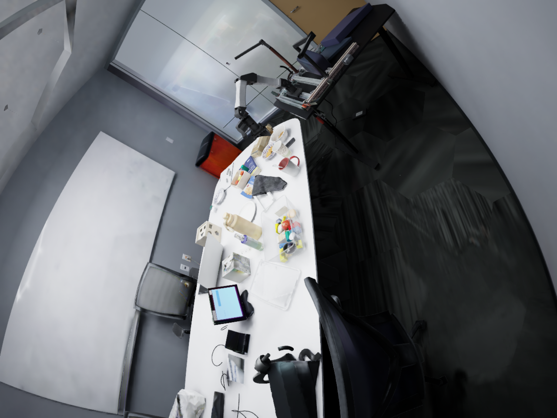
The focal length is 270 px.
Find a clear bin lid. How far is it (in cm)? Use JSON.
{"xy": [280, 290], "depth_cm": 129.9}
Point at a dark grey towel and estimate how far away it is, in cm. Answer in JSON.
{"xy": [265, 186], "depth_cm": 175.5}
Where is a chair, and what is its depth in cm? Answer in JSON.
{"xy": [168, 292], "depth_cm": 239.5}
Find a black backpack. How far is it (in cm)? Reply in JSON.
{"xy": [292, 401], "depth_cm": 83.4}
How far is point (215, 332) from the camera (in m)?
1.550
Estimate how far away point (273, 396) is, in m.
0.884
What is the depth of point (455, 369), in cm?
108.4
